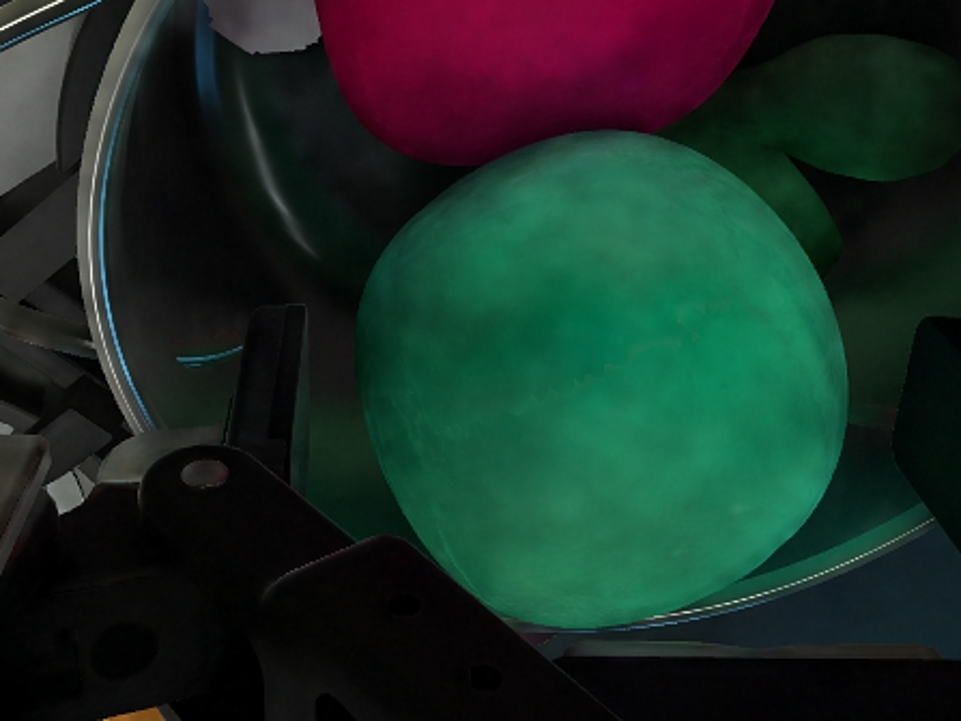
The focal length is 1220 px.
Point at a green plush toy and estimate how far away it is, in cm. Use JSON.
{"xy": [587, 377], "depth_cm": 13.3}
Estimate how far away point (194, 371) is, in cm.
16.2
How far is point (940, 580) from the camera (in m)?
0.203
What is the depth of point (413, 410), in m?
0.145
